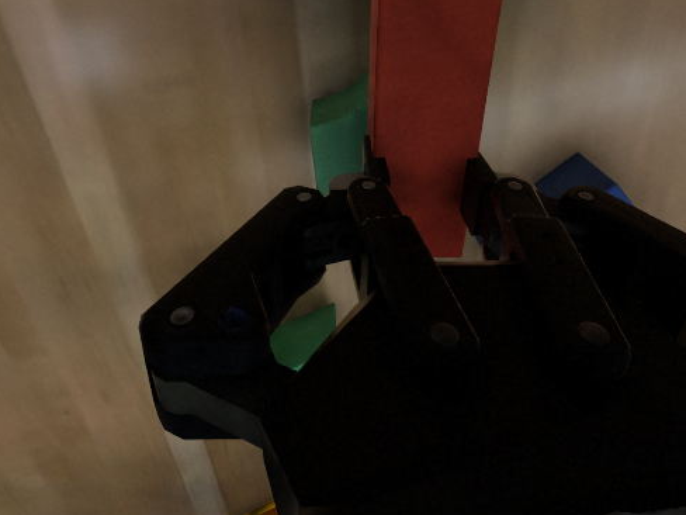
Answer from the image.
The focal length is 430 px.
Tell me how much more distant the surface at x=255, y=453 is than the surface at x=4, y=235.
approximately 145 millimeters
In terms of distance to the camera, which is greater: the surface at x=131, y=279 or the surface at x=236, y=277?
the surface at x=131, y=279
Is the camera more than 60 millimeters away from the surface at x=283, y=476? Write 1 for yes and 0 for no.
1
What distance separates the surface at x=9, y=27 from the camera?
approximately 178 millimeters
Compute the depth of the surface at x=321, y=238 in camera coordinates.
approximately 121 millimeters
